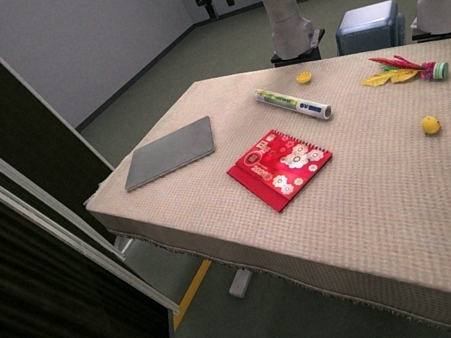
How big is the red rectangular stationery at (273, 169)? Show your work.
Actual size ≈ 18.4 cm
Edges: (252, 193), (302, 140)
Apparent size = √((302 - 252)² + (193 - 140)²) = 73 px
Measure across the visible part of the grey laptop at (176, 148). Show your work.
Actual size ≈ 30.7 cm
Edges: (128, 172), (212, 132)
Apparent size = √((212 - 128)² + (172 - 132)²) = 93 px
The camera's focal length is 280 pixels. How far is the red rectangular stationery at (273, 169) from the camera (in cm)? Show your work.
Depth = focal length × actual size / apparent size = 280 × 18.4 / 73 = 70.6 cm
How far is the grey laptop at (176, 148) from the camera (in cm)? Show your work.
Depth = focal length × actual size / apparent size = 280 × 30.7 / 93 = 92.4 cm
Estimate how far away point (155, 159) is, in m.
0.902
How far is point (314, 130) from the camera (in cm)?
72.8
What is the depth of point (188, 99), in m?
1.198
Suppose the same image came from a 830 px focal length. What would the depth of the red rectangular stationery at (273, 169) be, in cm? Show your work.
Depth = focal length × actual size / apparent size = 830 × 18.4 / 73 = 209.2 cm
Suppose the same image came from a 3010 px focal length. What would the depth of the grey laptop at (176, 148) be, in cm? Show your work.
Depth = focal length × actual size / apparent size = 3010 × 30.7 / 93 = 993.6 cm
